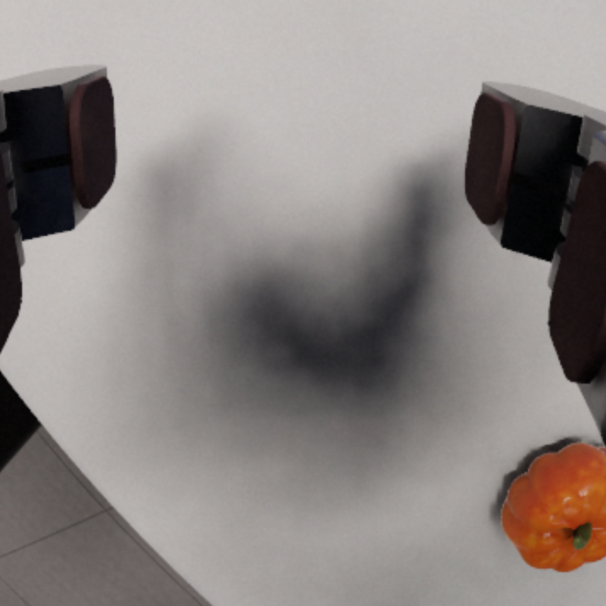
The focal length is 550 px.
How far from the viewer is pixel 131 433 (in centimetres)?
31.5

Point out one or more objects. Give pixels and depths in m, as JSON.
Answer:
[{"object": "orange pumpkin", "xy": [564, 521], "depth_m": 0.262}]

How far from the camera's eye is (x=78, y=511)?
1.28m

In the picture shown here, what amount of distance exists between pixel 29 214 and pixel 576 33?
0.26 m

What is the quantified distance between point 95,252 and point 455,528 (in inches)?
10.98

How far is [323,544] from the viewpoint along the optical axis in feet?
1.10

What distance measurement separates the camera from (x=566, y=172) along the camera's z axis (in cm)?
10.2

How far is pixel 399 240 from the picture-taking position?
27.0 centimetres

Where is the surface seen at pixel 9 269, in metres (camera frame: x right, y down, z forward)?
(-0.045, -0.005, 0.075)

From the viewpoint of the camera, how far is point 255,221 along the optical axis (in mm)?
271

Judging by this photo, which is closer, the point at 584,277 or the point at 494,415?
the point at 584,277

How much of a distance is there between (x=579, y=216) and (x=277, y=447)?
0.865 feet

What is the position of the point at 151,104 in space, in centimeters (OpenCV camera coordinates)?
(-7.6, -9.9, 25.4)

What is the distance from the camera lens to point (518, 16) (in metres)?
0.23

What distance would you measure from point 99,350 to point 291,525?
16.2 cm

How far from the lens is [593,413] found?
6.6 centimetres

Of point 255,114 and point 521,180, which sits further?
point 255,114

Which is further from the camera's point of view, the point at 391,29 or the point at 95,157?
the point at 391,29
